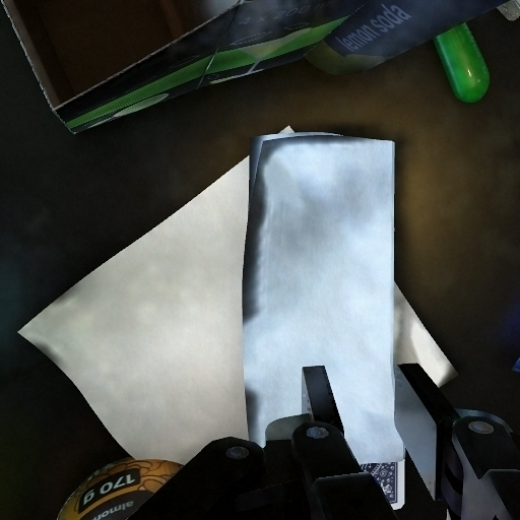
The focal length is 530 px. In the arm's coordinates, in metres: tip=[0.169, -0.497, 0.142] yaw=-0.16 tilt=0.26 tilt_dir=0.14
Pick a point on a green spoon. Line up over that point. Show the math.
Green spoon: pixel (466, 68)
Going straight down, the gripper lands at: (272, 324)
Error right in the image ~ 0.112 m
Error up in the image ~ 0.123 m
Image right, in the arm's axes = (cos(yaw), sin(yaw)) = (cos(-0.16), sin(-0.16)) = (0.987, -0.159)
Image up, in the arm's axes = (-sin(yaw), cos(yaw)) = (0.159, 0.987)
Move = error right * image right + error up * image up = 0.112 * (0.987, -0.159) + 0.123 * (0.159, 0.987) = (0.130, 0.104) m
New position = tip + move = (0.169, -0.497) + (0.130, 0.104) = (0.299, -0.393) m
Length of the move = sqrt(0.130**2 + 0.104**2) = 0.166 m
Lined up already (within 0.02 m)? 0.166 >= 0.02, so no
